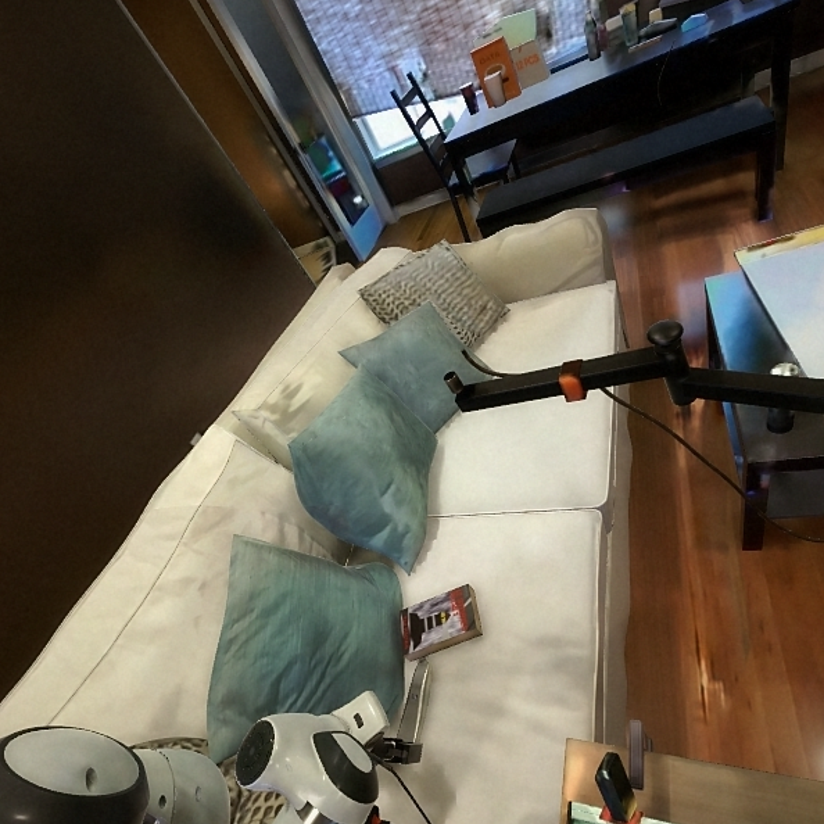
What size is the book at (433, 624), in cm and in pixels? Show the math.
Real size ≈ 17.7 cm
Edge pixels: (400, 637), (476, 608)
Apparent size = √((476 - 400)² + (637 - 608)²) = 81 px
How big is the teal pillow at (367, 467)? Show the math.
Real size ≈ 36.1 cm
Edge pixels: (313, 419), (427, 520)
Apparent size = √((427 - 313)² + (520 - 419)²) = 152 px
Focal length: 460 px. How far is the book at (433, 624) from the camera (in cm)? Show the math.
Distance = focal length · real size / apparent size = 460 · 17.7 / 81 = 100.5 cm
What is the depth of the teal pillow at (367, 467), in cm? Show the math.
Distance = focal length · real size / apparent size = 460 · 36.1 / 152 = 109.2 cm
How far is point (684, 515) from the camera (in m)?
1.484
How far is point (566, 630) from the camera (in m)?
0.892
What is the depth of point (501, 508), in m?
1.168
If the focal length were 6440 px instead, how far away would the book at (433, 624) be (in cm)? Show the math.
Distance = focal length · real size / apparent size = 6440 · 17.7 / 81 = 1407.3 cm
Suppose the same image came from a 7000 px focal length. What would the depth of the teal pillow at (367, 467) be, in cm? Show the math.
Distance = focal length · real size / apparent size = 7000 · 36.1 / 152 = 1662.5 cm
